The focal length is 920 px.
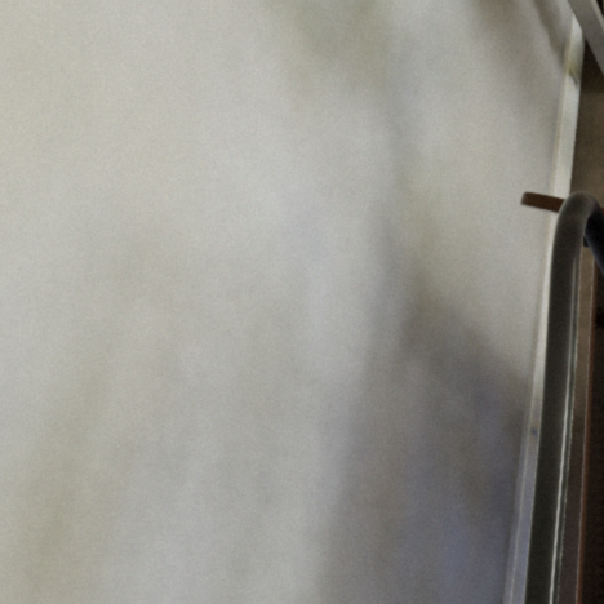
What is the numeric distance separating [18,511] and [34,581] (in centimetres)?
4.6

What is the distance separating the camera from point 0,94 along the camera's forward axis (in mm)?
511

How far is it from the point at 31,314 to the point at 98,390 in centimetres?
7.9

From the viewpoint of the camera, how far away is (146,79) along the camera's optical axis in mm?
621

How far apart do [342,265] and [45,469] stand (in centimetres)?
41.0

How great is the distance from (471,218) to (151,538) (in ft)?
2.398

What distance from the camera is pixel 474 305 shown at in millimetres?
1273

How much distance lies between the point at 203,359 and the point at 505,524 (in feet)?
2.946

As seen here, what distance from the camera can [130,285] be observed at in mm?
621

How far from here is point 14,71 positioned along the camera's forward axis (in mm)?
519

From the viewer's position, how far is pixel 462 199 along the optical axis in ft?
3.973

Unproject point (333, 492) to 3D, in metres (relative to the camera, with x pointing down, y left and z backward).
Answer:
(0.182, -0.031, -0.910)

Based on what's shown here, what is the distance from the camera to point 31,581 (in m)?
0.561

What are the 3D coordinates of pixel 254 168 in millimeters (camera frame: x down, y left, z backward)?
(-110, 38, -749)

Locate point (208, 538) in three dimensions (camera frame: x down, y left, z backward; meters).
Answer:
(0.178, 0.070, -0.722)

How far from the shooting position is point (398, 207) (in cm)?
101.8

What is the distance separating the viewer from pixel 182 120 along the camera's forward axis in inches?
25.96
